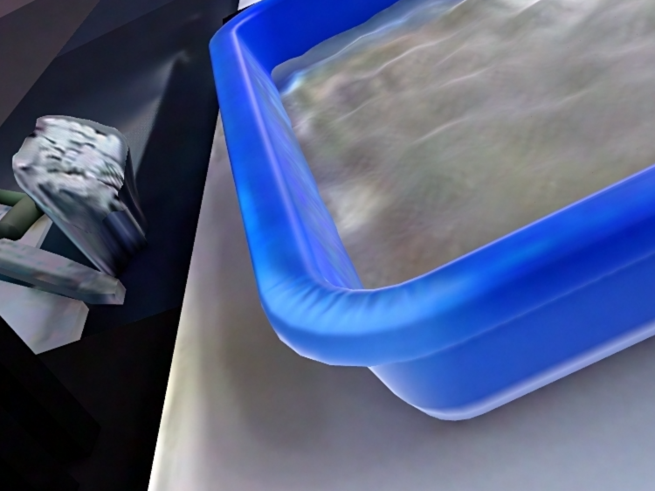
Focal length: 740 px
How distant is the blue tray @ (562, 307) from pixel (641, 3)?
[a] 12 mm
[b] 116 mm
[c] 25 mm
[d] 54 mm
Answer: [b]
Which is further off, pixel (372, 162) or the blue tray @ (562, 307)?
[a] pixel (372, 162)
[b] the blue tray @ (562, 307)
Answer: [a]
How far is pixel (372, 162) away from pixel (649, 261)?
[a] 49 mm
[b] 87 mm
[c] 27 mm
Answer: [b]
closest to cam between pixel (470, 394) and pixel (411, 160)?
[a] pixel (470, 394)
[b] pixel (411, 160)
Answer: [a]
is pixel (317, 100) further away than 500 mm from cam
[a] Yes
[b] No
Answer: [b]
